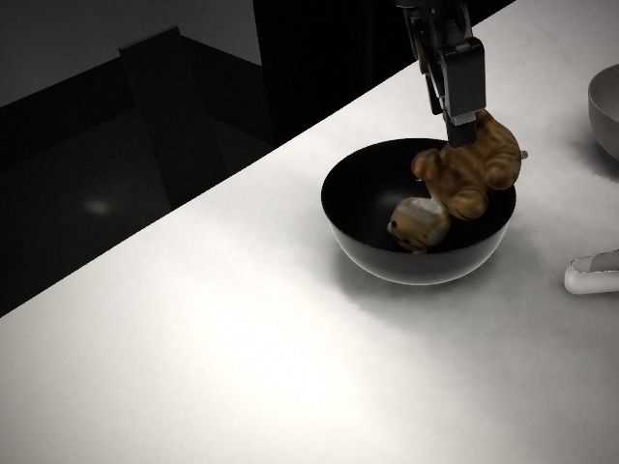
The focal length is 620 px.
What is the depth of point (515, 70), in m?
0.834
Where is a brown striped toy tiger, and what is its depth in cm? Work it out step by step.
Location: (451, 176)
Edges: (387, 230), (514, 136)
Apparent size = sqrt((514 - 387)**2 + (230 - 136)**2) = 158 px
Actual size ~ 13.9 cm
Distance = focal length * actual size / apparent size = 620 * 13.9 / 158 = 54.5 cm
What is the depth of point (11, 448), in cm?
46.1
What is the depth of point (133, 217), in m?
1.903
